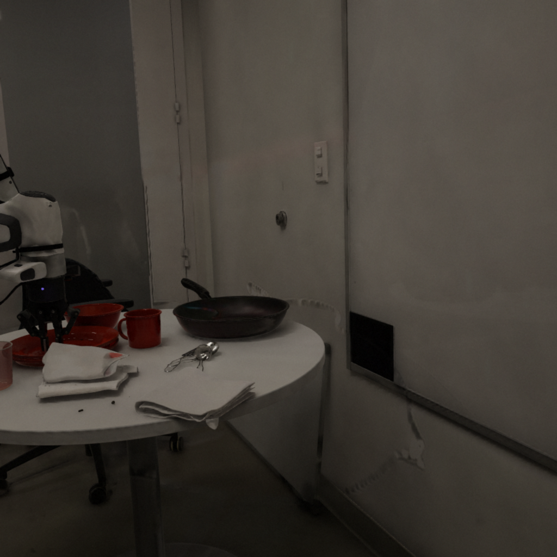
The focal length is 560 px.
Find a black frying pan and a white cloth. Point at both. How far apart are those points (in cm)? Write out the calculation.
Black frying pan: pixel (193, 320), depth ~ 138.4 cm
White cloth: pixel (91, 377), depth ~ 106.9 cm
Offset across the image ~ 17.1 cm
Depth offset = 138.4 - 106.9 = 31.5 cm
Total distance = sqrt(offset across the image**2 + depth offset**2) = sqrt(17.1**2 + 31.5**2) = 35.8 cm
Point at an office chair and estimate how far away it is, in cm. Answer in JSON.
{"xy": [93, 496], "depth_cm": 201.7}
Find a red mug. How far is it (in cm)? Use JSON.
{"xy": [144, 330], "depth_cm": 134.0}
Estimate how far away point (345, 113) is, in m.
1.600
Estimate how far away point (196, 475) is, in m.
2.208
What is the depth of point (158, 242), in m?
2.719
